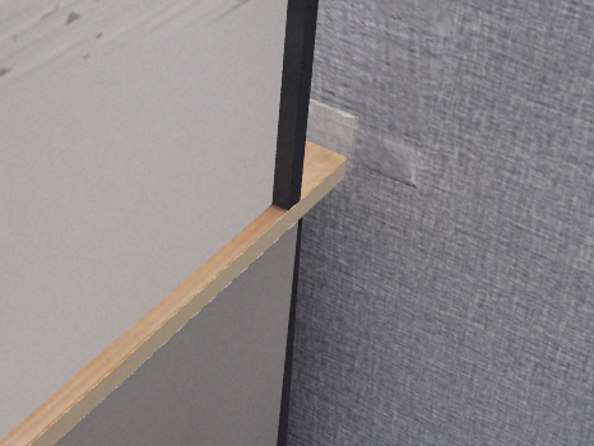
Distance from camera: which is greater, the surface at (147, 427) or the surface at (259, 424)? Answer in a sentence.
The surface at (259, 424) is more distant.
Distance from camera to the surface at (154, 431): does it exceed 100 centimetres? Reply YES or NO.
NO
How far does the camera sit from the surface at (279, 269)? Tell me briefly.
65.8 centimetres.
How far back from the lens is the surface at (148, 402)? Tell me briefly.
58.5 centimetres or so.
